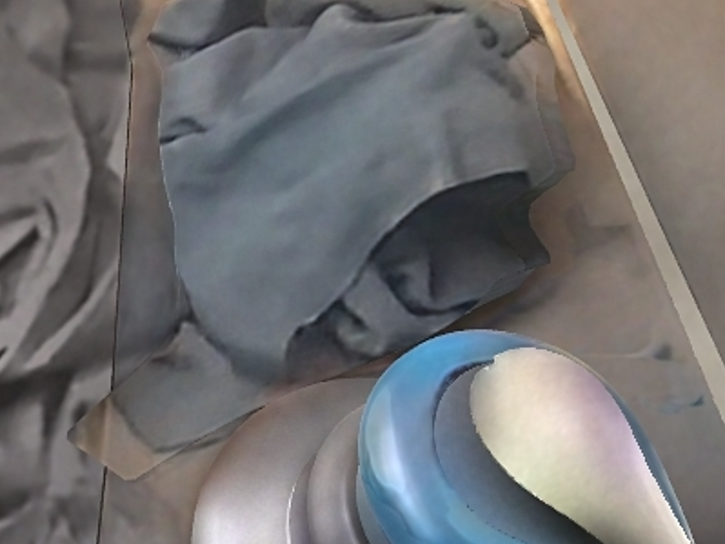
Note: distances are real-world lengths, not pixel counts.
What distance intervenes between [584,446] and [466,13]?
22.5 centimetres

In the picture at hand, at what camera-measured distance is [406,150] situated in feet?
1.106

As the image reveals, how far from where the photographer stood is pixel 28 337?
1.003 ft

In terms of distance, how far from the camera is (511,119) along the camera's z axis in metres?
0.361

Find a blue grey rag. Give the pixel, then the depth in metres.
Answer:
[411,139], 0.341 metres

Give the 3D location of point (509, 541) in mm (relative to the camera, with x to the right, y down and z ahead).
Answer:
(31, 60, 219)

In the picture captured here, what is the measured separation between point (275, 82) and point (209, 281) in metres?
0.088

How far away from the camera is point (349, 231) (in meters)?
0.332

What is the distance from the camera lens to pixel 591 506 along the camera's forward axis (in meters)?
0.214

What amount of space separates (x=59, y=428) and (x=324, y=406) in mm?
88

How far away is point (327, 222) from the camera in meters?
0.332

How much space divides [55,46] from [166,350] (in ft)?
0.541

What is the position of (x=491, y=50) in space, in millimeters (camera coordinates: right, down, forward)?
(48, -87, 378)

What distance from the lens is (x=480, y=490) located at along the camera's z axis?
223 millimetres

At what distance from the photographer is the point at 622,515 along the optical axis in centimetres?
21.7
